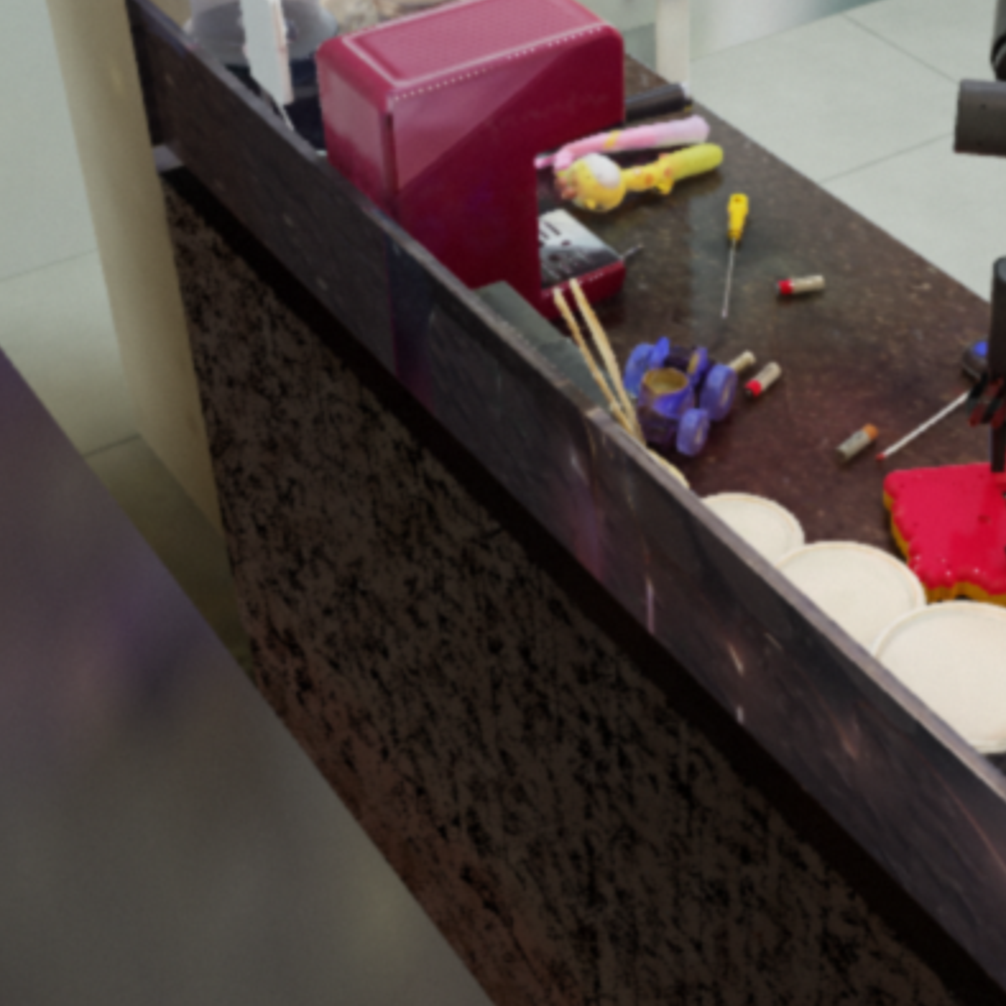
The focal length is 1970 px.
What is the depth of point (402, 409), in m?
1.930
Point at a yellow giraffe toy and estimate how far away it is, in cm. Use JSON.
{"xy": [598, 174], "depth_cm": 214.8}
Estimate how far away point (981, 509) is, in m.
1.746
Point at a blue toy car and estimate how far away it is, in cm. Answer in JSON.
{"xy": [683, 374], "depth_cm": 185.7}
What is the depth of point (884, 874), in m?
1.490
